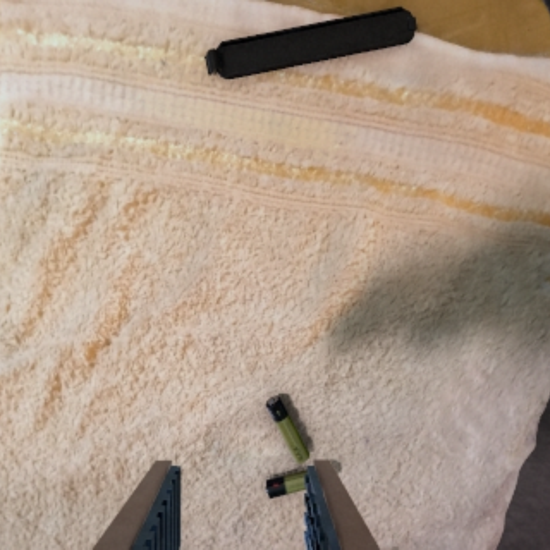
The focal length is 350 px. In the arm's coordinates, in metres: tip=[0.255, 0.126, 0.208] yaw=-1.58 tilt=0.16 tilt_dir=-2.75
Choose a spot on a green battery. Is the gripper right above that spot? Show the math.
Green battery: at (298, 483)
Spot straight below the gripper: (237, 357)
Gap right in the image ≈ 0.037 m
Gap up in the image ≈ -0.077 m
Image right, in the arm's axes = (cos(yaw), sin(yaw)) = (cos(-1.58), sin(-1.58)) = (-0.009, -1.000)
Image up, in the arm's axes = (-sin(yaw), cos(yaw)) = (1.000, -0.009)
Move = gap right · image right + gap up · image up = 0.037 · (-0.009, -1.000) + (-0.077) · (1.000, -0.009) = (-0.077, -0.036) m
New position = tip + move = (0.255, 0.126) + (-0.077, -0.036) = (0.178, 0.090) m
Distance to move = √((-0.077)² + (-0.036)²) = 0.085 m
Lined up (within 0.02 m)? 0.085 ≥ 0.02, so no
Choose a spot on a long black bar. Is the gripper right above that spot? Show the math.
Long black bar: at (320, 36)
Spot straight below the gripper: (237, 357)
Gap right in the image ≈ 0.046 m
Gap up in the image ≈ 0.181 m
Image right, in the arm's axes = (cos(yaw), sin(yaw)) = (cos(-1.58), sin(-1.58)) = (-0.009, -1.000)
Image up, in the arm's axes = (-sin(yaw), cos(yaw)) = (1.000, -0.009)
Move = gap right · image right + gap up · image up = 0.046 · (-0.009, -1.000) + 0.181 · (1.000, -0.009) = (0.181, -0.048) m
New position = tip + move = (0.255, 0.126) + (0.181, -0.048) = (0.436, 0.078) m
Distance to move = √(0.181² + (-0.048)²) = 0.187 m
Lined up (within 0.02 m)? 0.187 ≥ 0.02, so no
